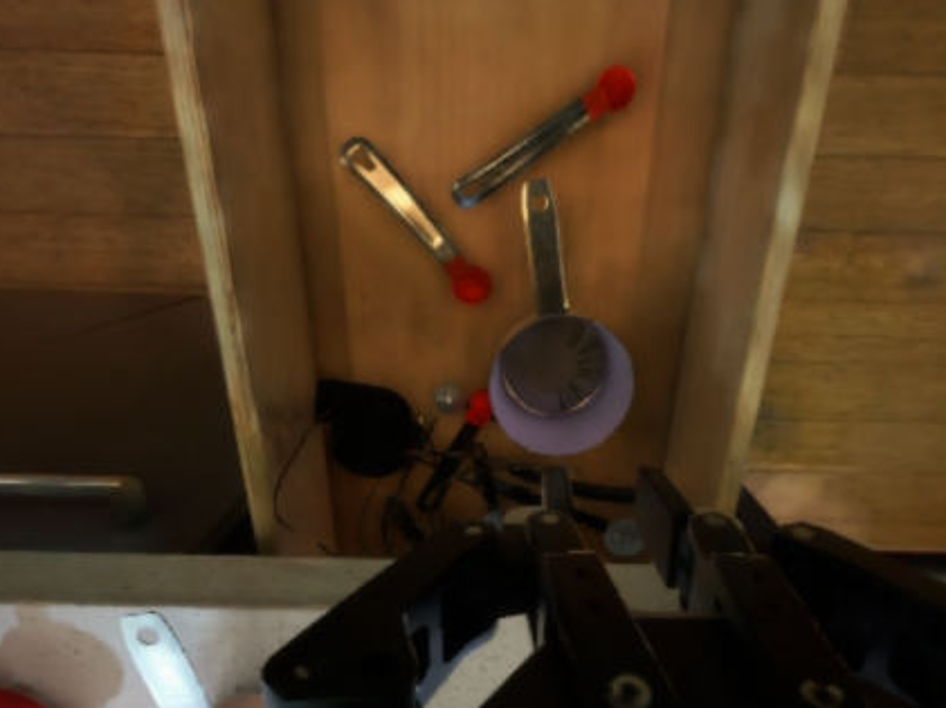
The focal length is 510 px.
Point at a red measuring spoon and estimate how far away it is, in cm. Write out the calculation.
Pixel: (562, 122)
Edge pixels: (458, 205), (633, 75)
Size in the image = √((633 − 458)² + (205 − 75)²) = 218 px
Physical size ≈ 11.5 cm
Distance from the camera = focal length × physical size / size in the image = 510 × 11.5 / 218 = 26.9 cm
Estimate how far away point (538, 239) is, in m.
0.270
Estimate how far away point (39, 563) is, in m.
0.244
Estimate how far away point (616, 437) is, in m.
0.357
